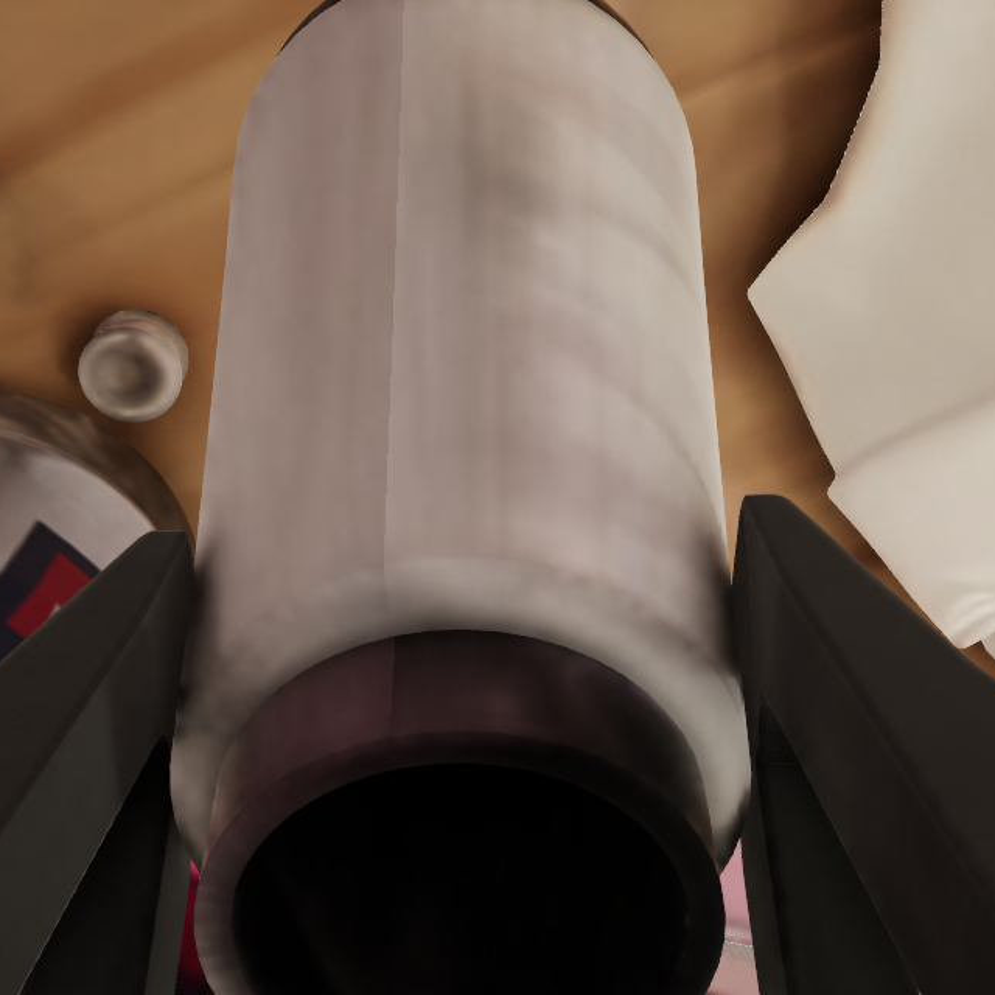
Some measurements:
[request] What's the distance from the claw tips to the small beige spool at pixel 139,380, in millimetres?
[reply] 203
